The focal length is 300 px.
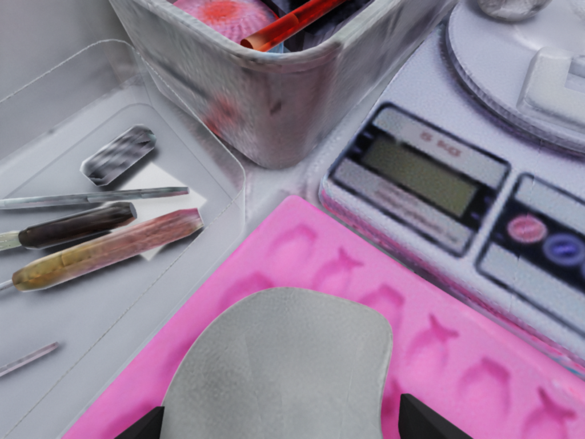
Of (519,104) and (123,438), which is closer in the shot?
(123,438)

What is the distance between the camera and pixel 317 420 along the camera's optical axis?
0.301ft

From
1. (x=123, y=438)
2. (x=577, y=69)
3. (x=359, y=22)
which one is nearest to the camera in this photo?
(x=123, y=438)

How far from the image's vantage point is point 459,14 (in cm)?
16.9

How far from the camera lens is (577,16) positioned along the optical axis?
17.0 centimetres

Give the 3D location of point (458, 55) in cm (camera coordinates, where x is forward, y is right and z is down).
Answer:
(15.3, 8.6, -8.5)

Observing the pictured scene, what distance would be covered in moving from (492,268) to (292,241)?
0.266ft

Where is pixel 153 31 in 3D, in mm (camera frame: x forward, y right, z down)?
(122, -57, -77)

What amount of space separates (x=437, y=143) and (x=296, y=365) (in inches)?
4.63

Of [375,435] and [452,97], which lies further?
[452,97]

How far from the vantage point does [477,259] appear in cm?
12.0

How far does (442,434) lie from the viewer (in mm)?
71

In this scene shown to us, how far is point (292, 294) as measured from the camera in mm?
109

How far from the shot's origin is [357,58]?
0.405 ft

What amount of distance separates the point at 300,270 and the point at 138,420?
7.1cm

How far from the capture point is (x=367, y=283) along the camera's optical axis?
0.402 feet

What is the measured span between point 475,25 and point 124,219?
207mm
